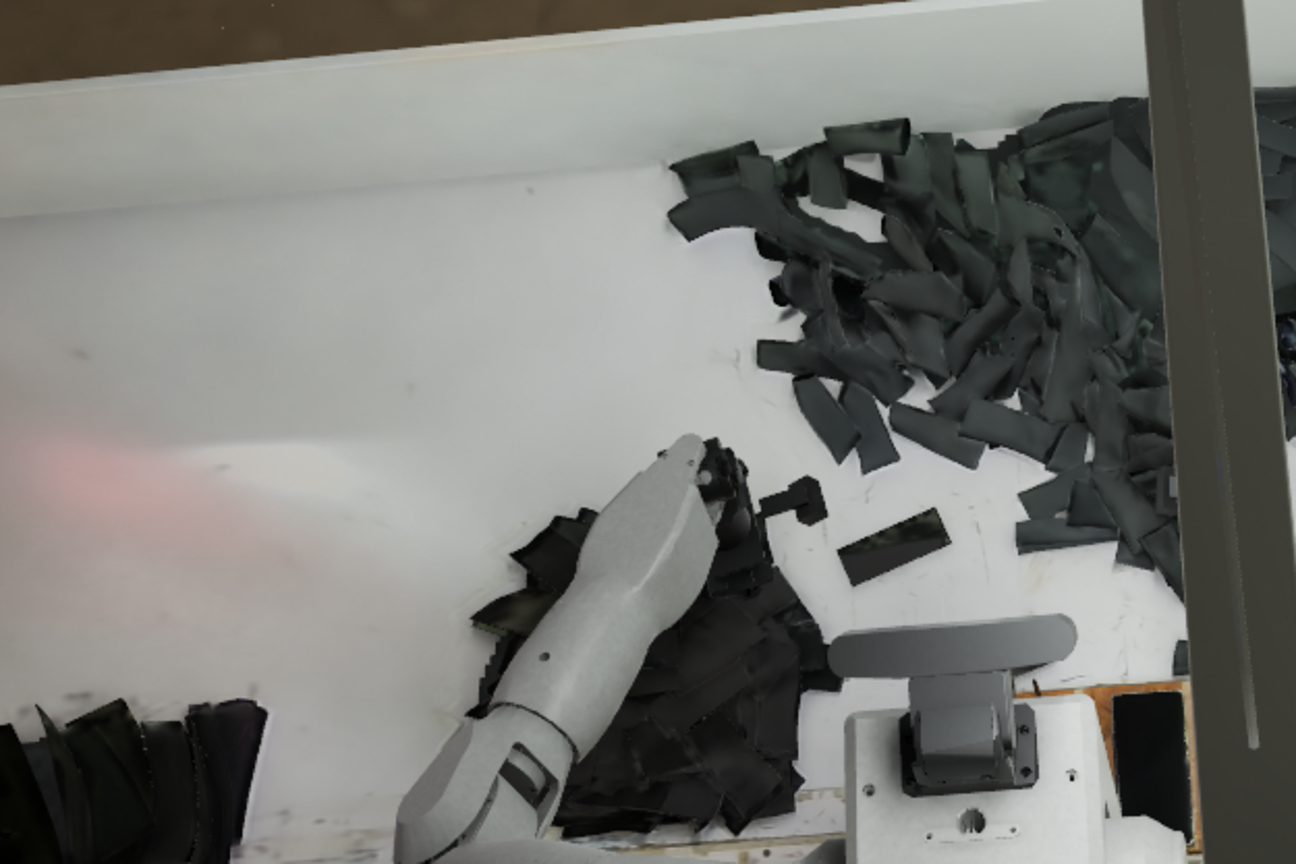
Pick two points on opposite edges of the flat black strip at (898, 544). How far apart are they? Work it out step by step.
Real size ≈ 11.5 cm
Endpoints: (844, 568), (943, 525)
Size in the image = √((943 − 844)² + (568 − 525)²) = 108 px
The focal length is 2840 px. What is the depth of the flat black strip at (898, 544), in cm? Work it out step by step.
Distance from the camera = focal length × real size ÷ size in the image = 2840 × 11.5 ÷ 108 = 302.4 cm
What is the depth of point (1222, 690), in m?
1.444
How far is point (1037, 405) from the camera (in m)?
3.067
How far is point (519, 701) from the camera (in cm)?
252.5
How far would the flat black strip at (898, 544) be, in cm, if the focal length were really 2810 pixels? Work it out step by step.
Distance from the camera = focal length × real size ÷ size in the image = 2810 × 11.5 ÷ 108 = 299.2 cm
